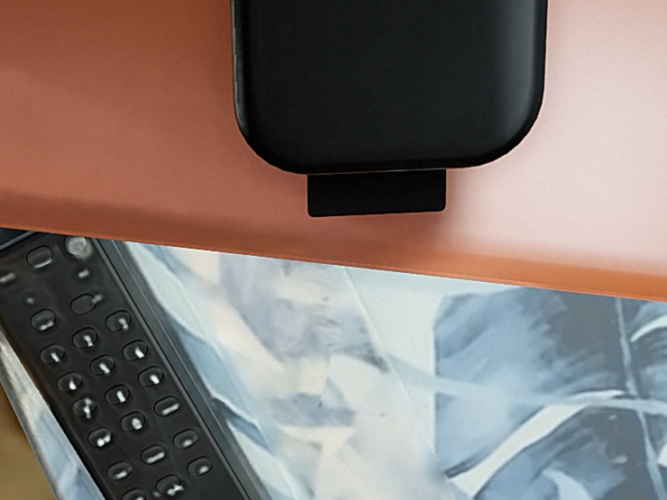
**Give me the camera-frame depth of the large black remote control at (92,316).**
29.1 cm

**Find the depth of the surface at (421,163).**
13.0 cm

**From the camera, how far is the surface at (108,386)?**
29.6 cm

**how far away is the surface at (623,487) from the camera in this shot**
33.3 cm

